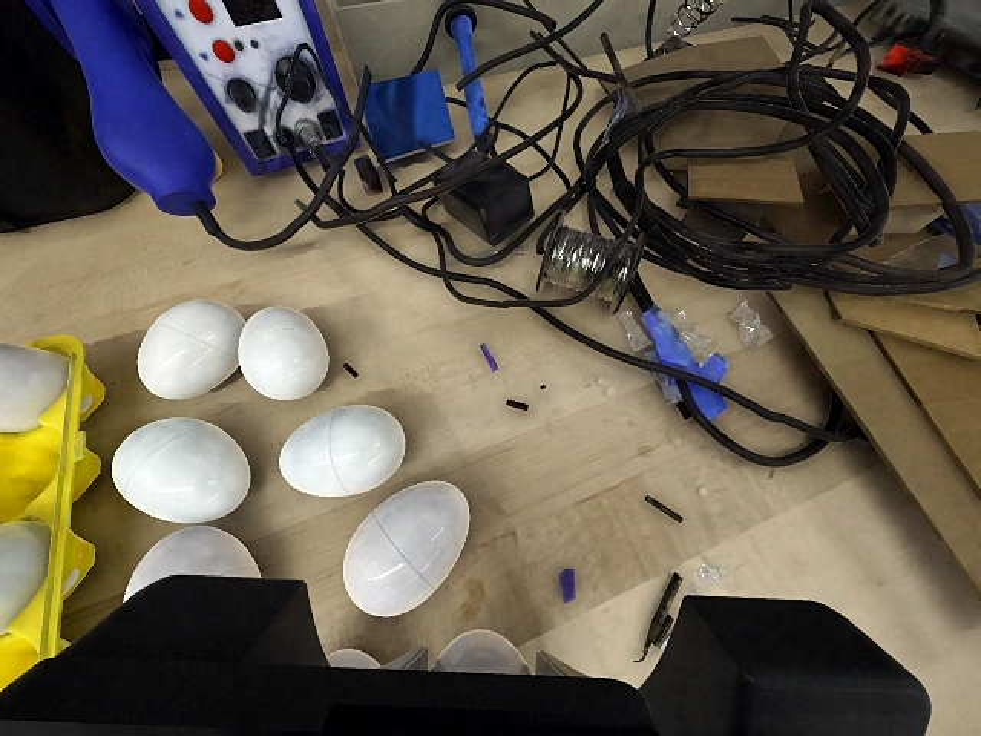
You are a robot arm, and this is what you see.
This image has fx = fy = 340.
the white egg at pixel (195, 351) depth from viewpoint: 18.4 cm
the solder wire spool at pixel (583, 264) depth from viewpoint: 20.8 cm
the solder wire spool at pixel (583, 264) horizontal offset from tool tip: Right by 6.1 cm
